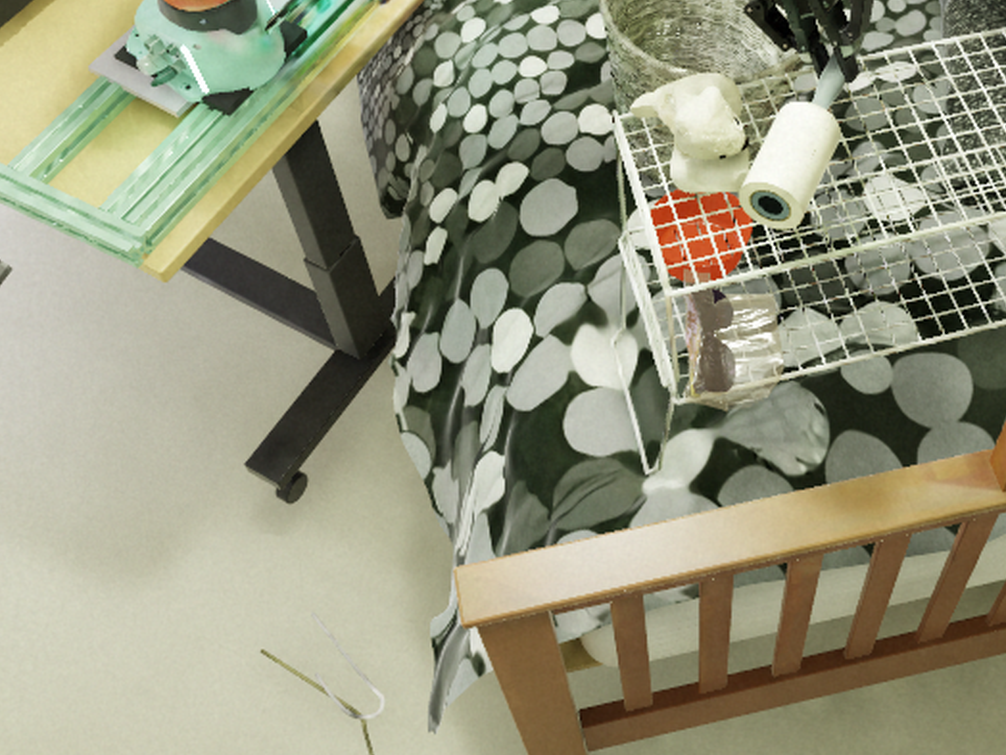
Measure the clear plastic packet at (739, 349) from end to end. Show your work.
Physical span ≈ 10.0 cm
Endpoints: (687, 349), (781, 349)
Span in pixels = 781 - 687 = 94 px
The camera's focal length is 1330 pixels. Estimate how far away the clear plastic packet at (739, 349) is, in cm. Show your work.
Distance = focal length * physical span / span in pixels = 1330 * 10.0 / 94 = 141.5 cm
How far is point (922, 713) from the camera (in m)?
2.163
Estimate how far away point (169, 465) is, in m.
2.439
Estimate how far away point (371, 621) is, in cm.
227.1
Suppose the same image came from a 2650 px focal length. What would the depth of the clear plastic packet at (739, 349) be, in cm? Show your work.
Distance = focal length * physical span / span in pixels = 2650 * 10.0 / 94 = 281.9 cm
